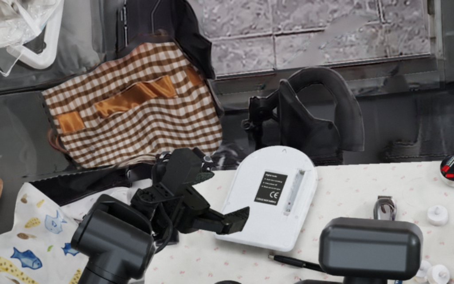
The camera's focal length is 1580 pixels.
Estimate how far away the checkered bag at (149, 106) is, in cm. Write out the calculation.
Real span ≈ 37.8 cm
Edges: (58, 133), (207, 90)
Apparent span = sqrt((207 - 58)^2 + (133 - 90)^2) = 155 px
Depth = focal length * real span / apparent span = 1580 * 37.8 / 155 = 385.3 cm
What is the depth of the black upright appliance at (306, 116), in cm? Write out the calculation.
Real span ≈ 26.6 cm
Edges: (247, 119), (361, 114)
Apparent span = sqrt((361 - 247)^2 + (119 - 114)^2) = 114 px
Depth = focal length * real span / apparent span = 1580 * 26.6 / 114 = 368.7 cm
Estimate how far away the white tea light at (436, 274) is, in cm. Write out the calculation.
Real span ≈ 4.1 cm
Edges: (427, 274), (450, 274)
Apparent span = 450 - 427 = 23 px
Depth = focal length * real span / apparent span = 1580 * 4.1 / 23 = 281.7 cm
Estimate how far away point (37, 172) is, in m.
3.749
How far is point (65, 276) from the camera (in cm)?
326.8
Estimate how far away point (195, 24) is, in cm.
396.7
